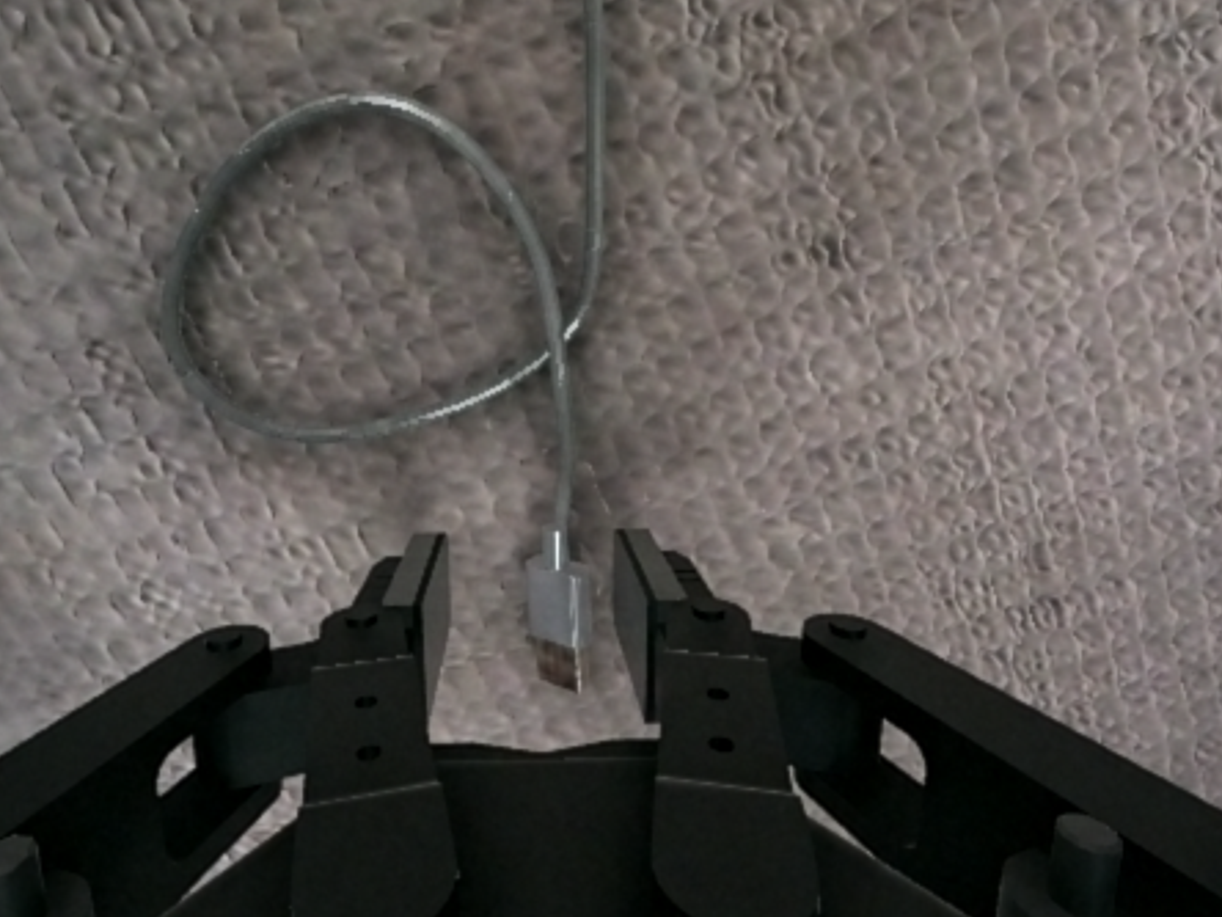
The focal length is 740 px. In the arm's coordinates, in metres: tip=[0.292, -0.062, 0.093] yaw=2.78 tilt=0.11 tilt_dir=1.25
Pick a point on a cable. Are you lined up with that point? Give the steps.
Cable: pixel (169, 315)
Going straight down, the gripper lands at: (528, 534)
Error right in the picture ≈ -0.073 m
Error up in the picture ≈ 0.054 m
Picture right, in the arm's axes = (cos(yaw), sin(yaw)) = (cos(2.78), sin(2.78)) = (-0.935, 0.354)
Picture up, in the arm's axes = (-sin(yaw), cos(yaw)) = (-0.354, -0.935)
Move = error right × picture right + error up × picture up = -0.073 × (-0.935, 0.354) + 0.054 × (-0.354, -0.935) = (0.049, -0.076) m
Goal = tip + move = (0.292, -0.062) + (0.049, -0.076) = (0.341, -0.138) m
Length of the move = √(0.049² + (-0.076)²) = 0.090 m
Lined up (within 0.02 m)? 0.090 ≥ 0.02, so no
